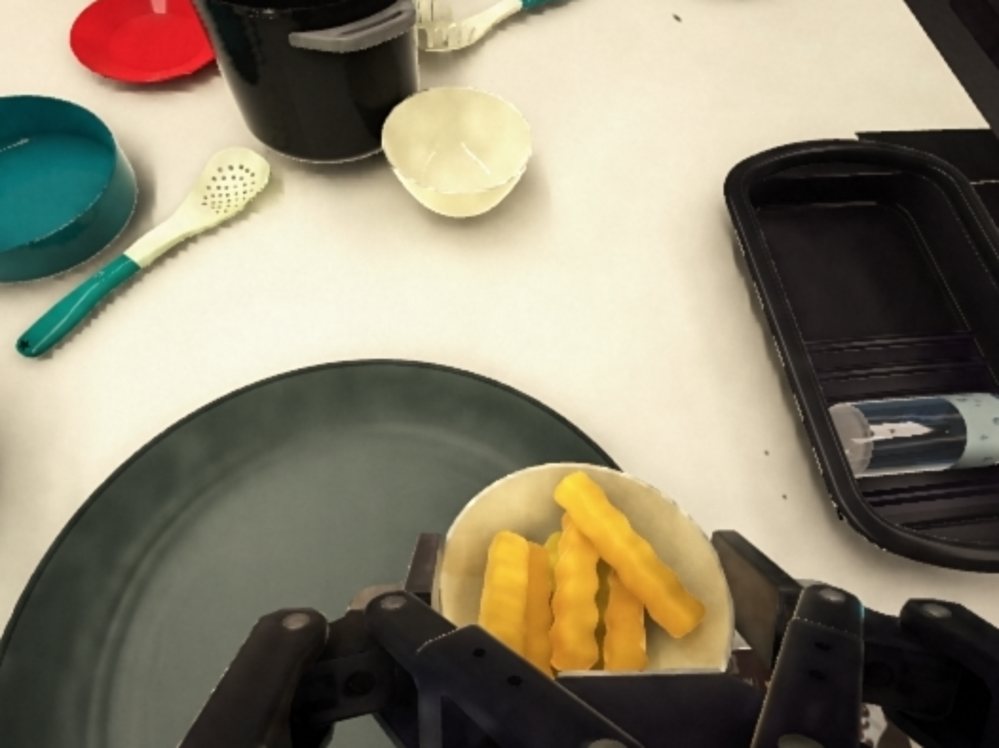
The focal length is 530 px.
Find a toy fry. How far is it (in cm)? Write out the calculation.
Pixel: (639, 555)
Edge pixels: (562, 480), (692, 628)
Span in pixels = √((692 - 562)² + (628 - 480)²) = 197 px
Real span ≈ 5.5 cm
Distance = focal length · real span / span in pixels = 530 · 5.5 / 197 = 14.8 cm
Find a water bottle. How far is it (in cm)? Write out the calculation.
Pixel: (933, 426)
Edge pixels: (947, 395), (953, 468)
Span in pixels = √((953 - 947)² + (468 - 395)²) = 73 px
Real span ≈ 3.5 cm
Distance = focal length · real span / span in pixels = 530 · 3.5 / 73 = 25.4 cm
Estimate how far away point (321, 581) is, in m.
0.23
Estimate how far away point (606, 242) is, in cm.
31.8
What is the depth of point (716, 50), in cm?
39.4
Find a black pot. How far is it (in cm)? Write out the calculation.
Pixel: (301, 65)
Edge pixels: (203, 30), (415, 30)
Span in pixels = 415 - 203 = 212 px
Real span ≈ 10.4 cm
Distance = focal length · real span / span in pixels = 530 · 10.4 / 212 = 26.0 cm
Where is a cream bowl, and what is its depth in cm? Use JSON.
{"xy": [468, 177], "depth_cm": 32.4}
